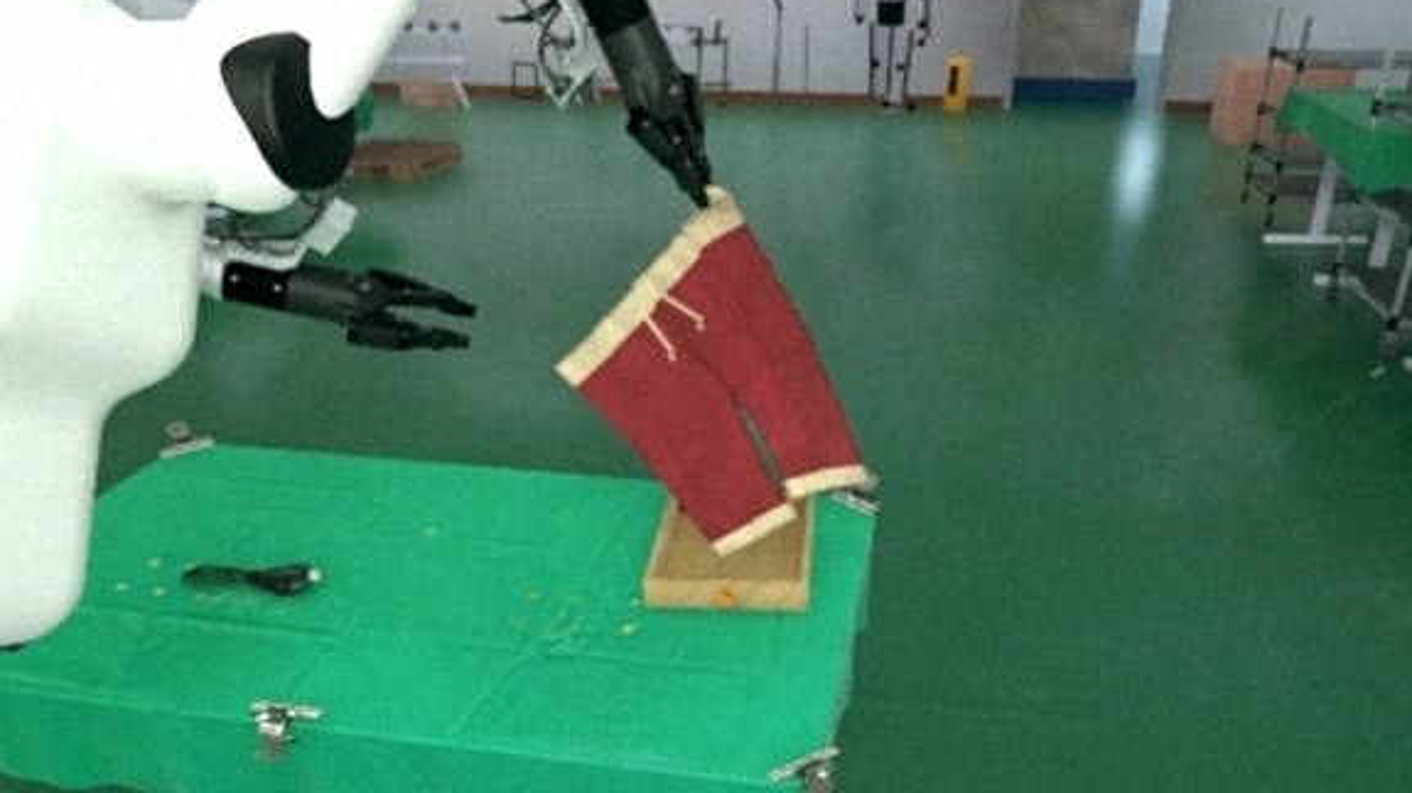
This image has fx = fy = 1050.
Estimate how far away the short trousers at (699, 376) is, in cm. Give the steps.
Physical size ≈ 34.4 cm
Edge pixels: (641, 277), (786, 522)
Apparent size = √((786 - 641)² + (522 - 277)²) = 285 px
Distance from the camera = focal length × physical size / apparent size = 1050 × 34.4 / 285 = 126.7 cm
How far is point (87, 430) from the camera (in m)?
0.65
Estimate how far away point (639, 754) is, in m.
1.09
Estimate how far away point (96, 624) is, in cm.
129.5
